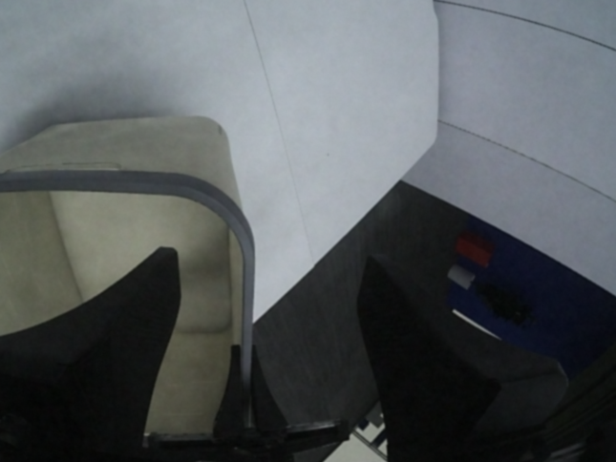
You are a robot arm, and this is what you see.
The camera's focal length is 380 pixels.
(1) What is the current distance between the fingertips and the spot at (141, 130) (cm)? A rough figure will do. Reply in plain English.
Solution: I'd put it at 24 centimetres.
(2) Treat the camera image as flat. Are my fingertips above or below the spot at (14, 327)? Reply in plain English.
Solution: In the camera image, the fingertips are above the spot at (14, 327).
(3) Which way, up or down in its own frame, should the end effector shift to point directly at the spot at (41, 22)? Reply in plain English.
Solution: It's up in the gripper's frame.
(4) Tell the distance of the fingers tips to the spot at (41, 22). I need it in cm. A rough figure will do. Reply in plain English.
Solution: Around 38 centimetres, I'd say.
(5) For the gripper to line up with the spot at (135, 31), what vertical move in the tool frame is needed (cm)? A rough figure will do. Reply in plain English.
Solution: Approximately 9 centimetres up.
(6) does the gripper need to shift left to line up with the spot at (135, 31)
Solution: yep
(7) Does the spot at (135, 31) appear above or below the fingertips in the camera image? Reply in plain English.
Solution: The spot at (135, 31) appears above the fingertips in the camera image.
